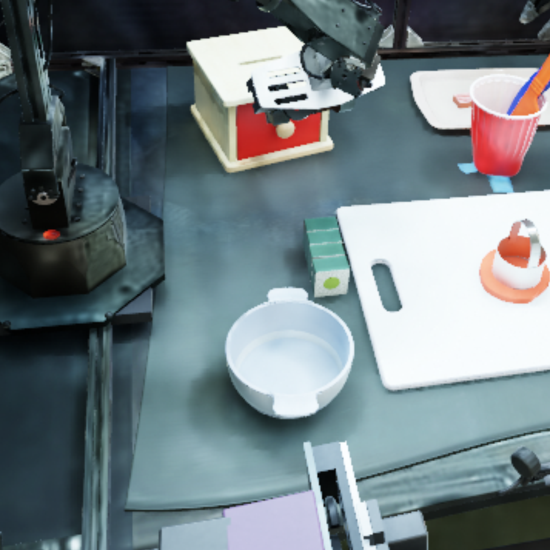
- distance camera to the light blue bowl at x=293, y=373: 89 centimetres
- camera range to the white cutting board at x=453, y=328: 92 centimetres
- depth order the spot at x=168, y=173 vs the spot at x=228, y=389 - farther: the spot at x=168, y=173
- nearer to lens (the steel biscuit cutter at x=516, y=279 / the spot at x=103, y=532): the spot at x=103, y=532
- the light blue bowl at x=293, y=373–the steel biscuit cutter at x=516, y=279 distance: 27 centimetres
- the spot at x=304, y=31 depth from viewpoint: 81 centimetres
- depth of the spot at x=375, y=127: 119 centimetres
